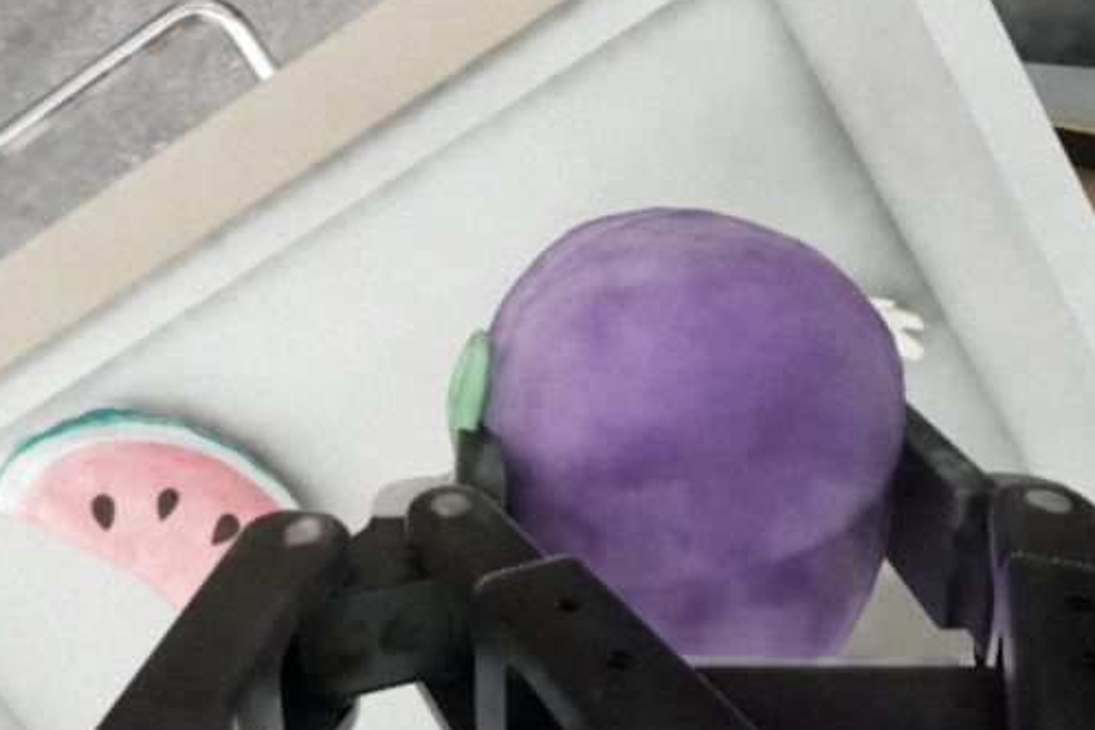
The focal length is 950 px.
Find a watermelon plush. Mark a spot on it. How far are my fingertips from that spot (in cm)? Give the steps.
Where the fingertips would meet: pixel (666, 432), depth ≈ 17.0 cm
Watermelon plush: pixel (126, 480), depth ≈ 29.0 cm
Forward = object depth - fingertip depth = 29.0 - 17.0 = 12.0 cm
Right of the fingertips ≈ -13.4 cm
Down from the fingertips ≈ 3.5 cm
Distance = sqrt(forward^2 + right^2 + down^2) = sqrt(12.0^2 + (-13.4)^2 + 3.5^2) = 18.3 cm
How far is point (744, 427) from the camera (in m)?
0.126
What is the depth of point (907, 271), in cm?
30.9
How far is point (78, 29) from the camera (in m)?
1.009
